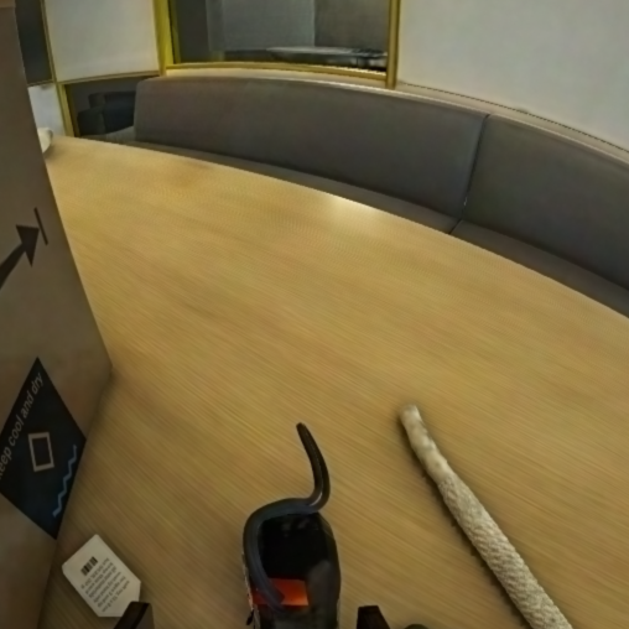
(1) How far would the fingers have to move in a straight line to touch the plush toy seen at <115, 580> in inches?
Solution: The fingertips are 3.6 inches from the plush toy seen at <115, 580>.
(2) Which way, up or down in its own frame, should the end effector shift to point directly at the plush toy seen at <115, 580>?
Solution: In gripper coordinates, the vertical direction toward the plush toy seen at <115, 580> is down.
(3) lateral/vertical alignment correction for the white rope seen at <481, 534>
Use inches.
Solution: It needs 4.7 inches to the right and 0.1 inches up.
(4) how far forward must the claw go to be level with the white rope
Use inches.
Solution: 2.1 inches ahead.
